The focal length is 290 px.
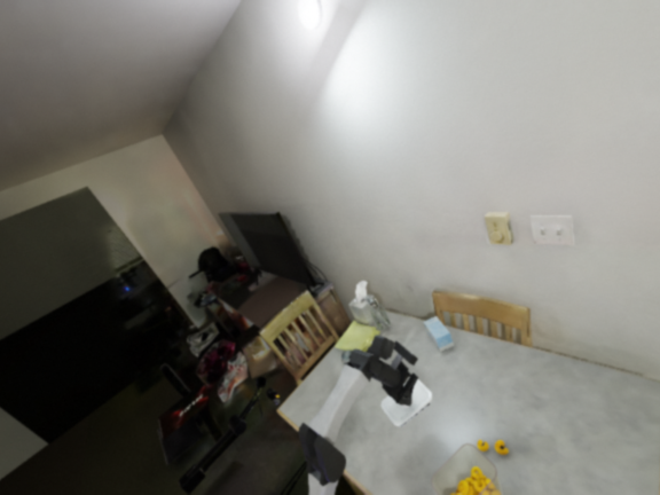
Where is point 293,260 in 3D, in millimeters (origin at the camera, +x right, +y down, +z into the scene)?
(-262, 100, 2205)

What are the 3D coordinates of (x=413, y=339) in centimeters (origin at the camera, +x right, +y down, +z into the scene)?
(41.0, 44.8, 139.4)

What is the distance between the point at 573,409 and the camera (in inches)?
34.65

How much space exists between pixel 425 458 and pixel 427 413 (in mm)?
155

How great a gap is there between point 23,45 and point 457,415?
202.1 cm

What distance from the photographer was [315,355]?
6.386 feet

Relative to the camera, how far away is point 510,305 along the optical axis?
1154 millimetres

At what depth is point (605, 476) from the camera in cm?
72.9

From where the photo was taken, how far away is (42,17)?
3.217ft

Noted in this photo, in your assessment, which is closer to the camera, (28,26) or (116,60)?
(28,26)

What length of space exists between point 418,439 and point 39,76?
6.967ft

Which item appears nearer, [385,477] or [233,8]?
[385,477]

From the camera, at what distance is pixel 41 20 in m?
0.99

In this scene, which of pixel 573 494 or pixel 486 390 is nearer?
pixel 573 494

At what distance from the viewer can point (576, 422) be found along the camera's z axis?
0.85 meters

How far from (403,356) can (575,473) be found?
1.731 ft

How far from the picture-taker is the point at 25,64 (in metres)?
1.18
